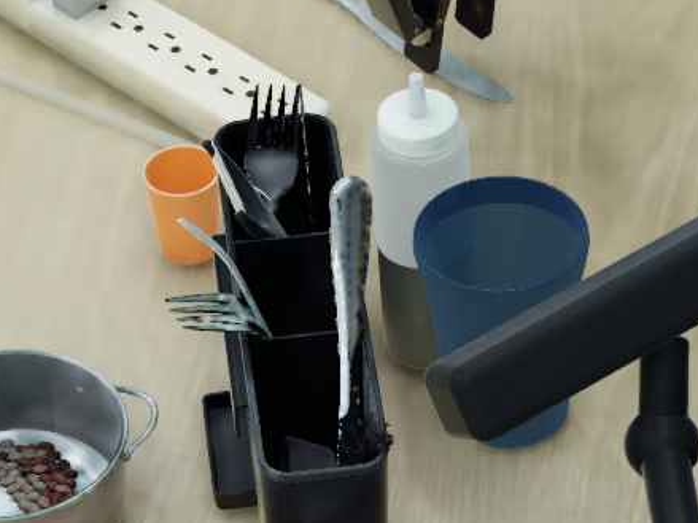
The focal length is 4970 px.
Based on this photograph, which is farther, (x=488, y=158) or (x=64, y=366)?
(x=488, y=158)

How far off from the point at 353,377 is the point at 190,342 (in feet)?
0.62

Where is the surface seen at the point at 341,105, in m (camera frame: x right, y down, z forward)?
(-0.004, -0.084, 2.681)

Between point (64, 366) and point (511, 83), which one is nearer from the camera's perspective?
point (64, 366)

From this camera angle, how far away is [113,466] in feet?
7.88

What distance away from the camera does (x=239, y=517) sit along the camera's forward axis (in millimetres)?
2452

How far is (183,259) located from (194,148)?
59 millimetres

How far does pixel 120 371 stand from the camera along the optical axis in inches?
99.80

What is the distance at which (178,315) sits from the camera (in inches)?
100.94

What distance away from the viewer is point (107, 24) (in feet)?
8.86

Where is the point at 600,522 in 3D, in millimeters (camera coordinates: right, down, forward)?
(123, 128, 2435)

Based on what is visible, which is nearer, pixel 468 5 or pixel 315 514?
pixel 315 514

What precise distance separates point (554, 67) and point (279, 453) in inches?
14.20

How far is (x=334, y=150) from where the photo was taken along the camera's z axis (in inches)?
97.78

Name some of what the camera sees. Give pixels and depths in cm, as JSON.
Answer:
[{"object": "black utensil", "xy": [269, 228], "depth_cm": 244.5}, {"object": "thin translucent strip", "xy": [35, 91], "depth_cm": 269.6}]

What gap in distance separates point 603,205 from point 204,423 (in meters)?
0.26

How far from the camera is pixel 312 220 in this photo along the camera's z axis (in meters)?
2.50

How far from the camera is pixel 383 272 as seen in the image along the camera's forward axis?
2.49m
